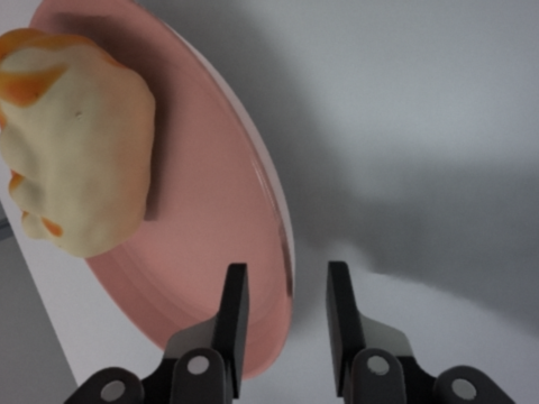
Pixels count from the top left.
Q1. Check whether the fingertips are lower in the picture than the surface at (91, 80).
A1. Yes.

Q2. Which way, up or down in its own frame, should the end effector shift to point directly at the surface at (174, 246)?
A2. Down.

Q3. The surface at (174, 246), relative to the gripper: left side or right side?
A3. Left.

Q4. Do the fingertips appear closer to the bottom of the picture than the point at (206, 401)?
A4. No.

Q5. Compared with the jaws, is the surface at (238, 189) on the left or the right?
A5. Left.

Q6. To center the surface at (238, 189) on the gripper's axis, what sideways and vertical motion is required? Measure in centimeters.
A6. Left 2.1cm, then up 1.2cm.

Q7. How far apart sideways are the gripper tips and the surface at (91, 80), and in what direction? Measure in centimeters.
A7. Left 7.5cm.

